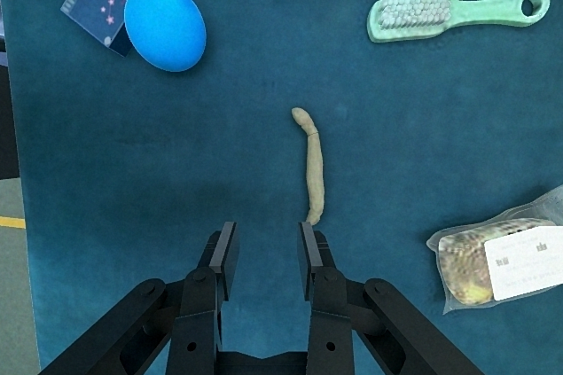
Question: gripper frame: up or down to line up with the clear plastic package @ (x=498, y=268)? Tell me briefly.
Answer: The gripper should go down.

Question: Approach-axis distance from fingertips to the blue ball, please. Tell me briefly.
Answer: Looks like 10.2 centimeters.

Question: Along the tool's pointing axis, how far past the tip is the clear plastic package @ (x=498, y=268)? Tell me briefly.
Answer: About 6.6 centimeters, forward only.

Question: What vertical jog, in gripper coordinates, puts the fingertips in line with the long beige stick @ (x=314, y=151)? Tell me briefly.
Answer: The gripper should go 1.7 centimeters up.

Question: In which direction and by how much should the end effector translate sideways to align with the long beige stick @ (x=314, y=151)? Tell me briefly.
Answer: Something like 4.5 centimeters to the right.

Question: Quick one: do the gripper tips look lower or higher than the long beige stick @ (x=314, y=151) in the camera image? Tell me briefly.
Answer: The gripper tips are lower in the camera image.

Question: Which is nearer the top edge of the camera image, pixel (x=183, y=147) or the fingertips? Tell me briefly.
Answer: Pixel (x=183, y=147) is closer to the top edge than the fingertips.

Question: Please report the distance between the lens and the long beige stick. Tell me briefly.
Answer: About 23.4 centimeters from the camera.

